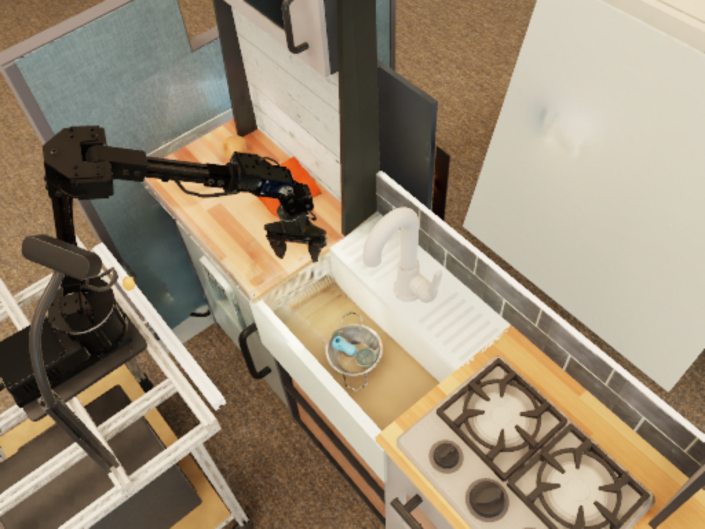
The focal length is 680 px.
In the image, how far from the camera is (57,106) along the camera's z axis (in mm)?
1143

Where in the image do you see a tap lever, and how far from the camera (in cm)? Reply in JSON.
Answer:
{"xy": [423, 292], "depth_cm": 106.7}

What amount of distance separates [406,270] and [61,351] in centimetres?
53.9

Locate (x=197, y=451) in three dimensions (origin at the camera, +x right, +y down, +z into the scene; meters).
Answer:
(-0.241, 0.290, 1.057)

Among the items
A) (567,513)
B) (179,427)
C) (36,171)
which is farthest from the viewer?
(36,171)

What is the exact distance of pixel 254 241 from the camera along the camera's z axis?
1213 millimetres

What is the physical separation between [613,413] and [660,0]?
782 millimetres

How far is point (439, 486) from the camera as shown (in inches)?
36.68

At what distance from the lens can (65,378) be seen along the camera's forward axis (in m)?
1.04

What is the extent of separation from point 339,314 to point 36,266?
3.507 feet

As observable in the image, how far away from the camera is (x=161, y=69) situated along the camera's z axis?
124.6 cm

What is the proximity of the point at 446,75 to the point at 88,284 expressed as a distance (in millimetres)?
1572

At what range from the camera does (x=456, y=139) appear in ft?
6.85

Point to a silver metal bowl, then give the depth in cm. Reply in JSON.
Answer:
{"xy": [349, 334], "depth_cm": 119.5}

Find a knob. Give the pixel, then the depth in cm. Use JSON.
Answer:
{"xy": [481, 502], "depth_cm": 89.4}

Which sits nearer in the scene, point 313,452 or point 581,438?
point 581,438

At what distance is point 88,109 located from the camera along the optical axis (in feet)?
3.90

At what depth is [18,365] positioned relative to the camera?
3.315 ft

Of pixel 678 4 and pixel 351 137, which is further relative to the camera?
pixel 678 4

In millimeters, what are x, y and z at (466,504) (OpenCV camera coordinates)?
(153, 323, 914)

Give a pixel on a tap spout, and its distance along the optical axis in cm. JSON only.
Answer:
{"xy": [386, 227], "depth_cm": 93.6}
